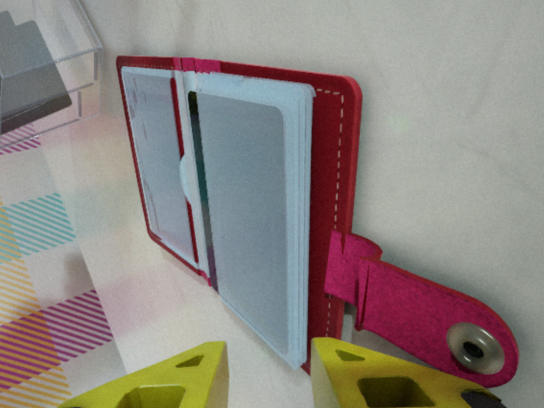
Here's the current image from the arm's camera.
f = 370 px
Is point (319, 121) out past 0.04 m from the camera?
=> yep
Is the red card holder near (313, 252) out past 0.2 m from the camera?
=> nope
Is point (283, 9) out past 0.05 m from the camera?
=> yep
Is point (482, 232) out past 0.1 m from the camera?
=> nope
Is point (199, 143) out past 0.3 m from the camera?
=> nope
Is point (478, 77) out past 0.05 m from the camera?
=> yep
